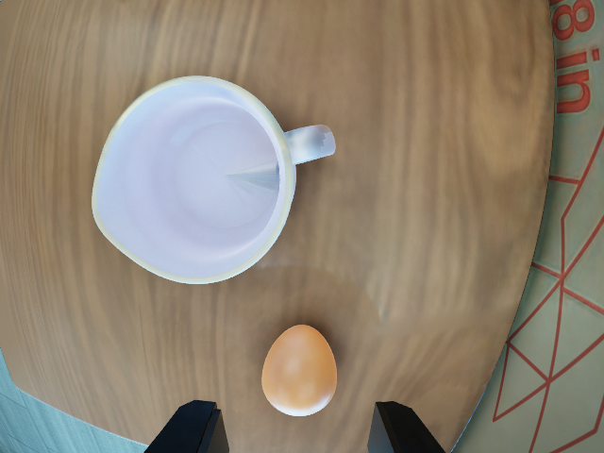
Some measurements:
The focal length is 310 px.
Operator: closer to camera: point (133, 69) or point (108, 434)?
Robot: Point (133, 69)
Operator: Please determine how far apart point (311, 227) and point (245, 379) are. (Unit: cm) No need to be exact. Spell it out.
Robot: Eight centimetres
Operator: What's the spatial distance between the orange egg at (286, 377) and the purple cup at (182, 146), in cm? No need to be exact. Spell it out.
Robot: Ten centimetres
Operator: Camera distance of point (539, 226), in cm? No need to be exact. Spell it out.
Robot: Twelve centimetres
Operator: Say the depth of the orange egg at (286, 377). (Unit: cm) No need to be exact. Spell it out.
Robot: Eleven centimetres
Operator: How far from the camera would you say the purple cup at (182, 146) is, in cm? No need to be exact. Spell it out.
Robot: Twelve centimetres
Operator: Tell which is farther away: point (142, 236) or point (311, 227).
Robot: Point (311, 227)
